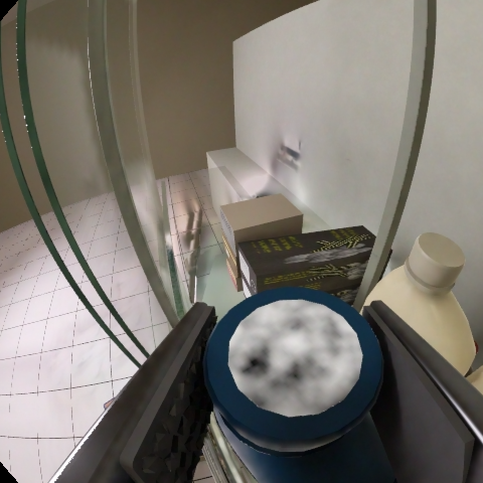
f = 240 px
> How far do the arm's fingertips sit from the small carton at pixel column 289, row 219?
a) 0.144 m
b) 1.299 m
c) 0.624 m
d) 0.300 m
d
